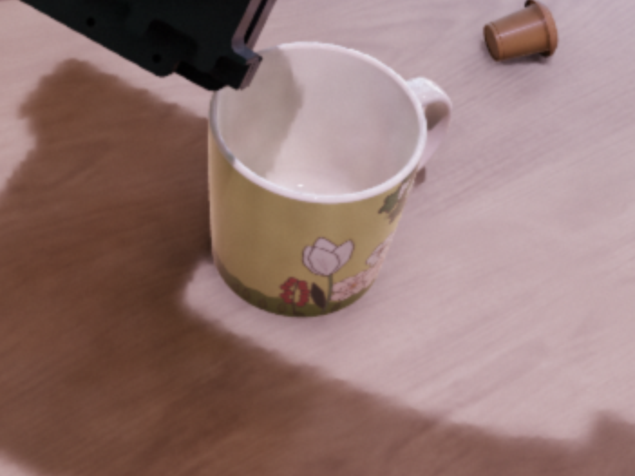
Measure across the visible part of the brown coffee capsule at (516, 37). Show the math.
True span ~ 3.7 cm
Endpoints: (489, 52), (554, 19)
Span in pixels = sqrt((554 - 489)**2 + (52 - 19)**2) = 73 px
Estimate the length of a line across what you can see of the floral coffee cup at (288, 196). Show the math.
True span ~ 10.6 cm
Endpoints: (240, 296), (359, 52)
Span in pixels = sqrt((359 - 240)**2 + (296 - 52)**2) = 271 px
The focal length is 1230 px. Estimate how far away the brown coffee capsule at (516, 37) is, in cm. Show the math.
Distance = focal length * true span / span in pixels = 1230 * 3.7 / 73 = 62.3 cm
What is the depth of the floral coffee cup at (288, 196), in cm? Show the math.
Distance = focal length * true span / span in pixels = 1230 * 10.6 / 271 = 48.1 cm
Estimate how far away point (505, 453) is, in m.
0.462
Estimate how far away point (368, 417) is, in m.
0.462
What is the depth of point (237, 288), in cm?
48.5
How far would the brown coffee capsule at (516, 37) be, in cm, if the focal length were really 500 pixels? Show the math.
Distance = focal length * true span / span in pixels = 500 * 3.7 / 73 = 25.3 cm
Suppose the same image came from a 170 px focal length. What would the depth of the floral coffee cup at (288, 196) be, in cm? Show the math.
Distance = focal length * true span / span in pixels = 170 * 10.6 / 271 = 6.6 cm
